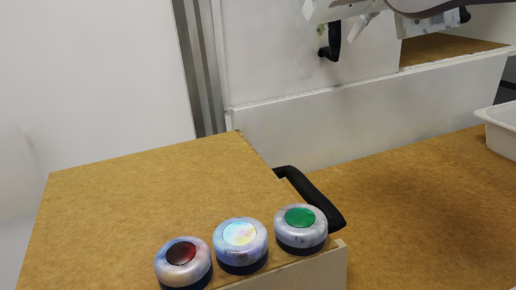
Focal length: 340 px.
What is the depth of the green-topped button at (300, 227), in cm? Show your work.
True span ≈ 7.3 cm
Endpoints: (300, 202), (300, 256)
Span in the image = 256 - 202 = 54 px
Distance from the camera = focal length * true span / span in the image = 340 * 7.3 / 54 = 46.0 cm
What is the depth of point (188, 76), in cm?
74.1
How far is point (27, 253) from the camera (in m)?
0.517
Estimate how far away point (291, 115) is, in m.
0.872
